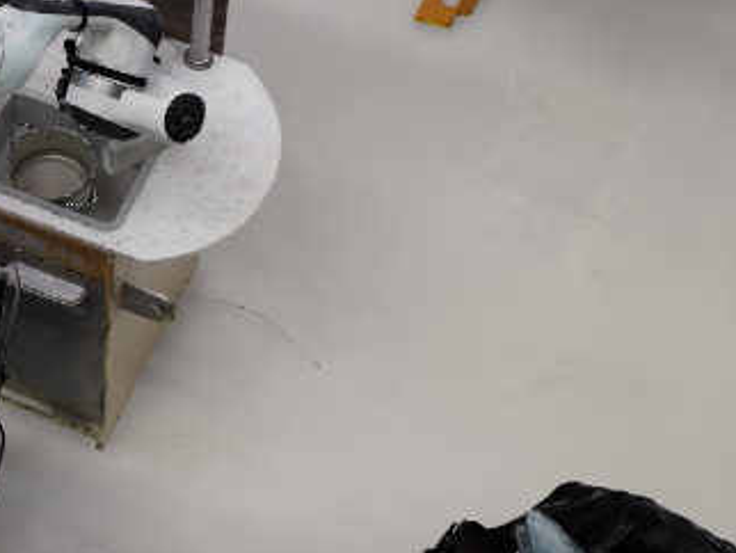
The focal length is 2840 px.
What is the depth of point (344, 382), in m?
4.58
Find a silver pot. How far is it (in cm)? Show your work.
Position in the image: (40, 172)
Opposite edges: (7, 159), (95, 173)
Size in the image = sqrt((95 - 7)^2 + (173 - 159)^2) = 89 px
True size ≈ 13.2 cm
Distance from the camera = focal length * true size / size in the image = 2840 * 13.2 / 89 = 421.2 cm
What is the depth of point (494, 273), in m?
4.71
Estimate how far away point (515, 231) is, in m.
4.75
